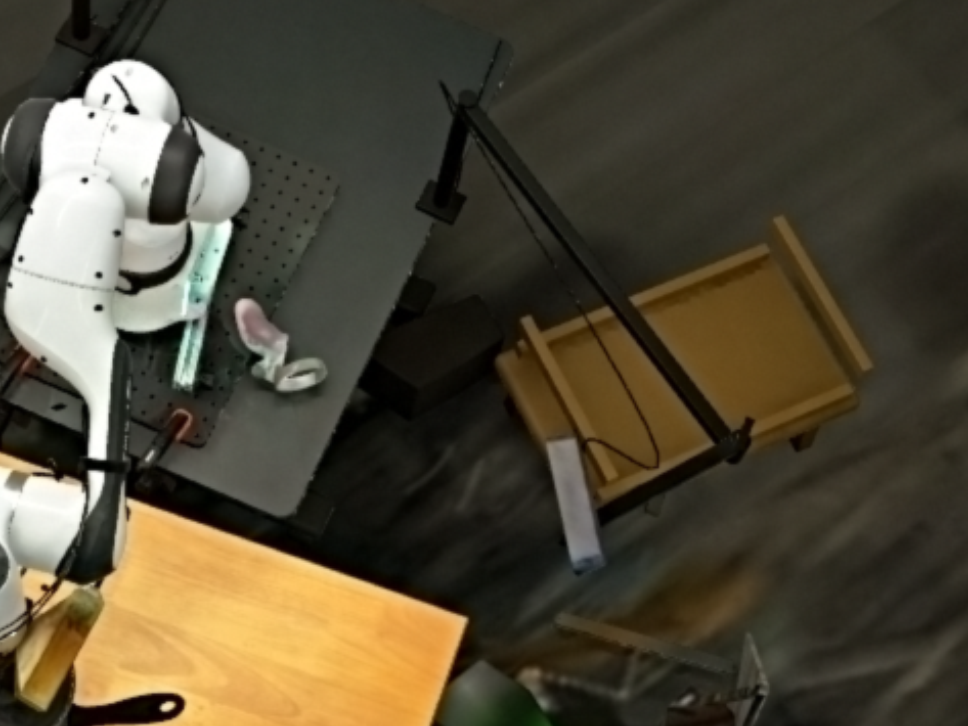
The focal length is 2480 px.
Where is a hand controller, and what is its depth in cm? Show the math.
Position in the image: (267, 336)
Opposite edges: (237, 322), (307, 386)
Apparent size = √((307 - 237)² + (386 - 322)²) = 95 px
Real size ≈ 12.7 cm
Depth = focal length · real size / apparent size = 2480 · 12.7 / 95 = 331.5 cm
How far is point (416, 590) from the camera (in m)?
4.014
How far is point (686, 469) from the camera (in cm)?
302.9
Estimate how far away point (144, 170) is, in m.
2.638
